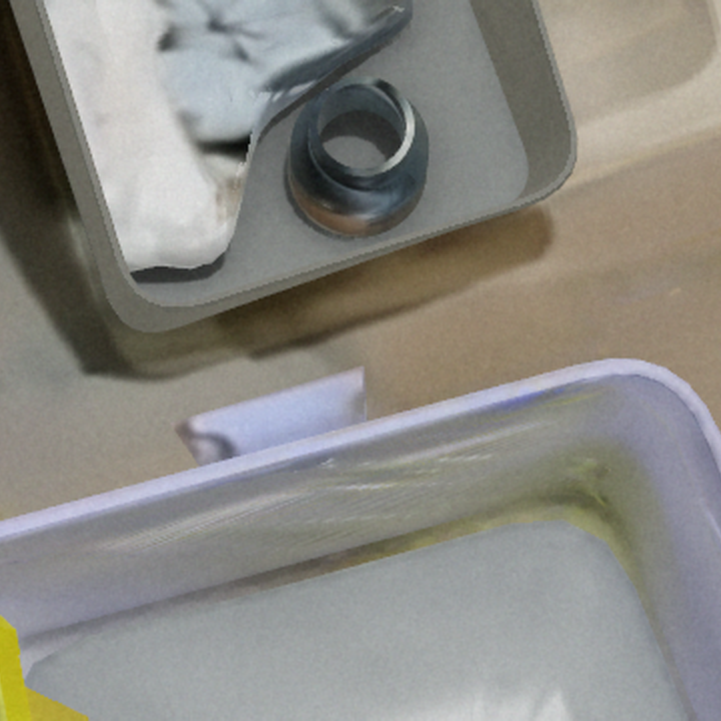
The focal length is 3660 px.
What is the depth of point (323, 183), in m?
1.203
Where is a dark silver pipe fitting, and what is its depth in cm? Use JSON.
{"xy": [333, 189], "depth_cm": 120.2}
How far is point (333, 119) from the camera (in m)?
1.244
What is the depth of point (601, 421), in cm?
111.4
